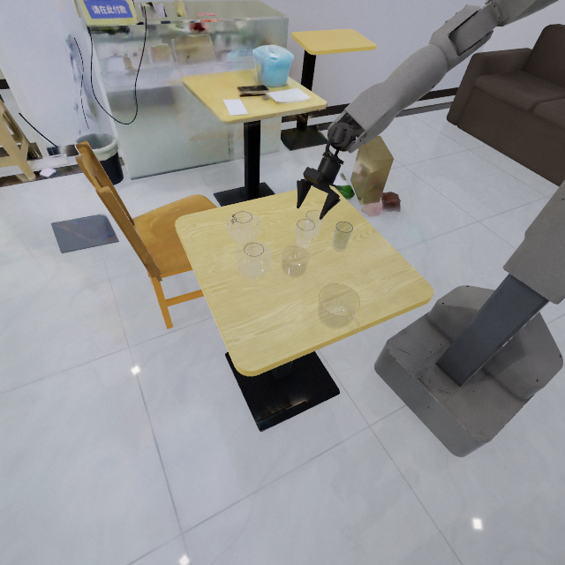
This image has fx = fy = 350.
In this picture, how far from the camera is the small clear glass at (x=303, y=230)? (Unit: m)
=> 1.00
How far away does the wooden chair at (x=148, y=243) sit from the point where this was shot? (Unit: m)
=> 1.51
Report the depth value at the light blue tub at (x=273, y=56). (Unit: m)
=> 1.80
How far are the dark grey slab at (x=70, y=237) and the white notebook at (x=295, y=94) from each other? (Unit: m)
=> 1.55
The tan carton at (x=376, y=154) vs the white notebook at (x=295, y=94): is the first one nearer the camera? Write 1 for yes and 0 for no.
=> 0
